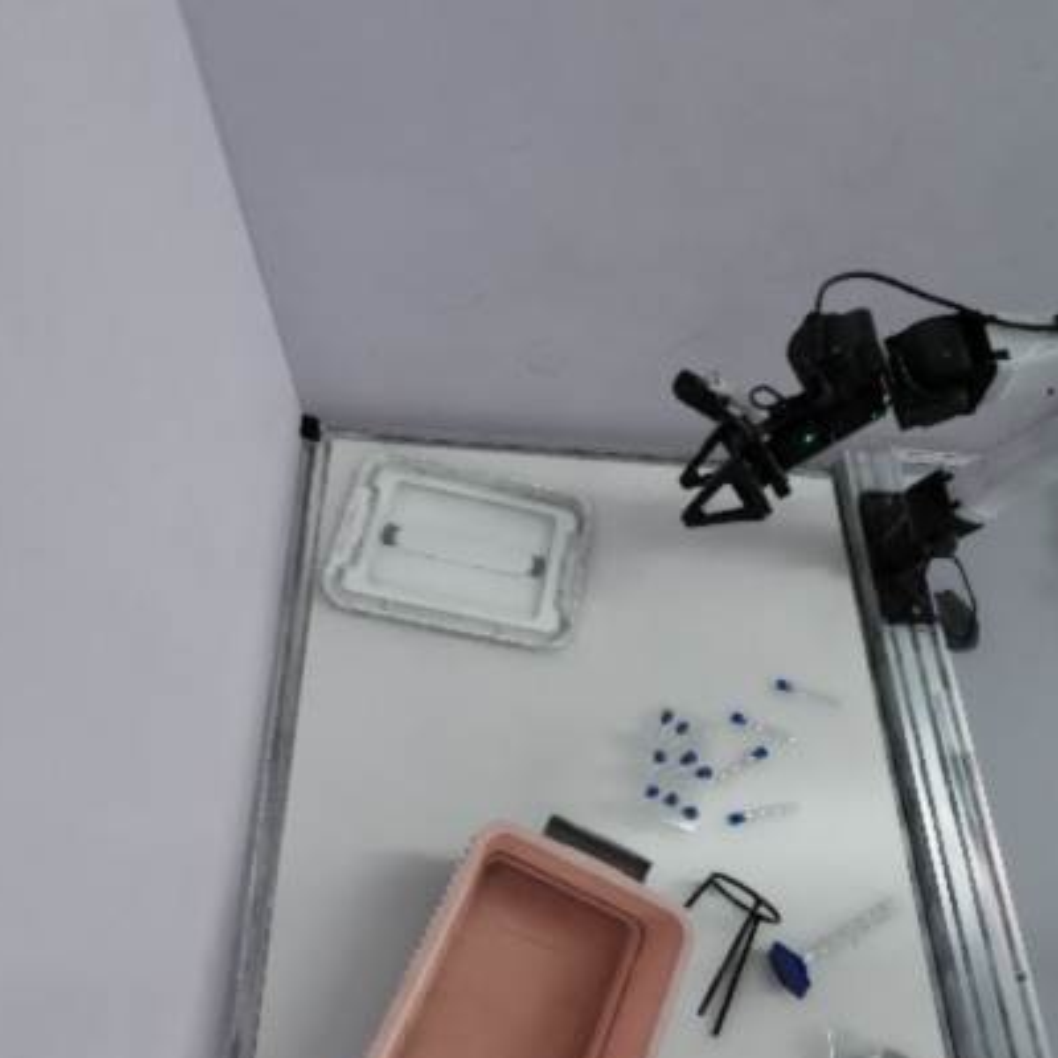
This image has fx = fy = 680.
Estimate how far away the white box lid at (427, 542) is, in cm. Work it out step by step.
Physical size ≈ 30.2 cm
Endpoints: (341, 523), (581, 576)
Size in the image = sqrt((581 - 341)^2 + (576 - 523)^2) = 246 px
Depth = focal length * physical size / size in the image = 680 * 30.2 / 246 = 83.5 cm
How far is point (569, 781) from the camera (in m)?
0.766
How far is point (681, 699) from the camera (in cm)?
82.5
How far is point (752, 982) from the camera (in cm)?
71.9
